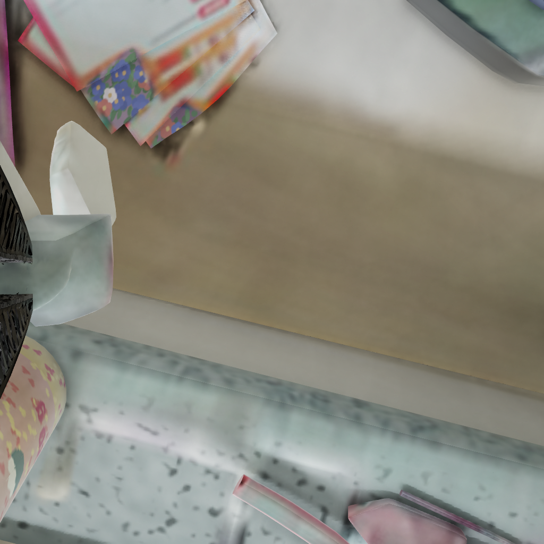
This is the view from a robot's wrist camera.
Input: How far do you reckon pixel [502, 2] is from pixel [99, 108]?
[A] 28.6 centimetres
[B] 19.7 centimetres
Output: A
Input: How far do you reckon pixel [126, 74] is from pixel [14, 189]?
[A] 28.1 centimetres
[B] 12.9 centimetres
Output: A
Input: How far do you reckon pixel [41, 24] is from pixel [76, 169]?
[A] 14.8 centimetres
[B] 25.6 centimetres
Output: B
Input: How far away from the viewer does pixel [76, 169] sit?
[A] 15.7 centimetres
[B] 73.3 centimetres
[C] 43.8 centimetres
[D] 26.2 centimetres
Output: D
Input: i need the depth for pixel [41, 24]
[A] 80.5 centimetres
[B] 46.1 centimetres
Output: B
Input: Estimate the distance between the camera and pixel [56, 212].
[A] 26.3 centimetres
[B] 44.1 centimetres
Output: A
Input: How far away does pixel [502, 2] sit from the point where this was shot?
[A] 18.7 centimetres
[B] 38.6 centimetres
Output: B
